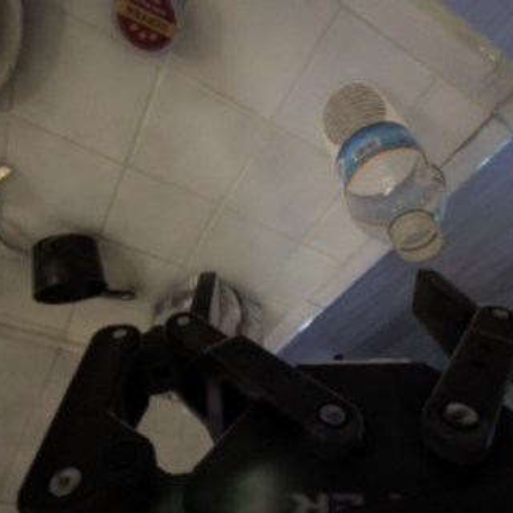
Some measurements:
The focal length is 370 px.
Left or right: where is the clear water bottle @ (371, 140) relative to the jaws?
Right for the clear water bottle @ (371, 140).
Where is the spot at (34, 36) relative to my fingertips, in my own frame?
Move the gripper 0.205 meters to the left, 0.131 meters up and 0.199 meters forward.
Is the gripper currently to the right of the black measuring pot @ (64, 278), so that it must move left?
yes
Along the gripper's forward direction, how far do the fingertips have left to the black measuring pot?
Looks like 0.198 meters.
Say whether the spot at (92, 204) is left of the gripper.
yes
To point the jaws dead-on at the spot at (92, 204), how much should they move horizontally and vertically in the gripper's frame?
To center the spot at (92, 204) on the tool axis, the gripper moves 0.206 meters to the left and 0.026 meters down.
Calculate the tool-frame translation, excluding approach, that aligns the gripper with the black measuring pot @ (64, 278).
To line the gripper up with the black measuring pot @ (64, 278) in its own frame, it should move 0.220 meters to the left and 0.090 meters down.
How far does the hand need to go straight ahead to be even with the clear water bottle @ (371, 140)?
Roughly 0.101 meters ahead of the tips.
